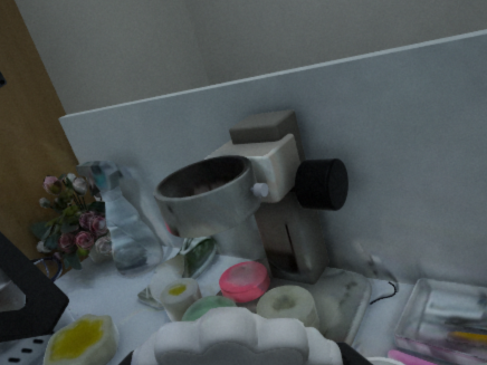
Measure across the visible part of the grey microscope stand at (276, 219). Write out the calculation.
True size ≈ 23.0 cm
Edge pixels: (214, 151), (364, 315)
Size in pixels = √((364 - 214)² + (315 - 151)²) = 222 px
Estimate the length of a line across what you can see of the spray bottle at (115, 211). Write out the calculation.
True size ≈ 18.8 cm
Edge pixels: (91, 161), (146, 272)
Size in pixels = √((146 - 91)² + (272 - 161)²) = 124 px
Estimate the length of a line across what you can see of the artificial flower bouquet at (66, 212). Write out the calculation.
True size ≈ 15.8 cm
Edge pixels: (60, 176), (78, 270)
Size in pixels = √((78 - 60)² + (270 - 176)²) = 96 px
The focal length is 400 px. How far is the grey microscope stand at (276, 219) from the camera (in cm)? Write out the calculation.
Distance from the camera = focal length · true size / size in pixels = 400 · 23.0 / 222 = 41.4 cm
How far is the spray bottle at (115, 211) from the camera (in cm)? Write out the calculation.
Distance from the camera = focal length · true size / size in pixels = 400 · 18.8 / 124 = 60.6 cm
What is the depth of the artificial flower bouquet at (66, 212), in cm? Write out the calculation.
Distance from the camera = focal length · true size / size in pixels = 400 · 15.8 / 96 = 65.8 cm
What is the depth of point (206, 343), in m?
0.076
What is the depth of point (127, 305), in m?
0.570
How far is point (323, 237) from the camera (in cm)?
46.3
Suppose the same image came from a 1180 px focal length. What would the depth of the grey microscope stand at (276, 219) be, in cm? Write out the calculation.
Distance from the camera = focal length · true size / size in pixels = 1180 · 23.0 / 222 = 122.3 cm
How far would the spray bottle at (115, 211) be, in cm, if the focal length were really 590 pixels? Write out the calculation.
Distance from the camera = focal length · true size / size in pixels = 590 · 18.8 / 124 = 89.5 cm
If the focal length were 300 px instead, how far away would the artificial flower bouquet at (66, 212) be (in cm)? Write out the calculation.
Distance from the camera = focal length · true size / size in pixels = 300 · 15.8 / 96 = 49.4 cm
